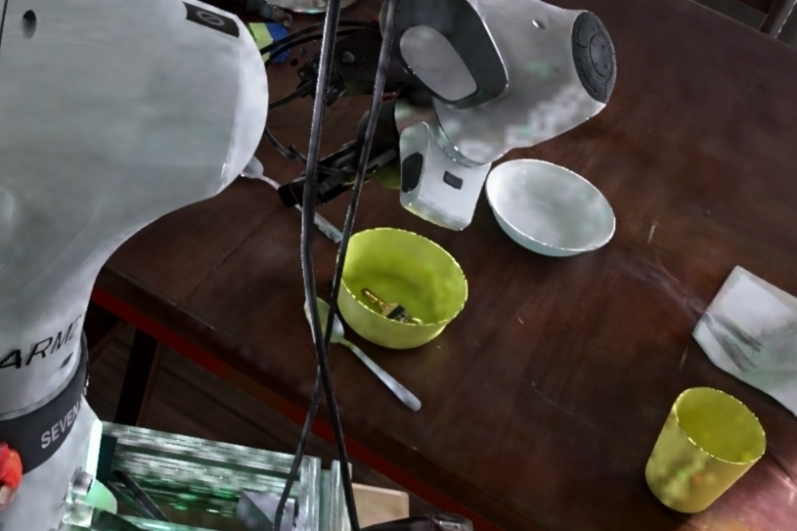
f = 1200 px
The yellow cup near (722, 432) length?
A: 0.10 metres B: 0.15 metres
A
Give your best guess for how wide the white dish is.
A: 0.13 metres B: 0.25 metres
A
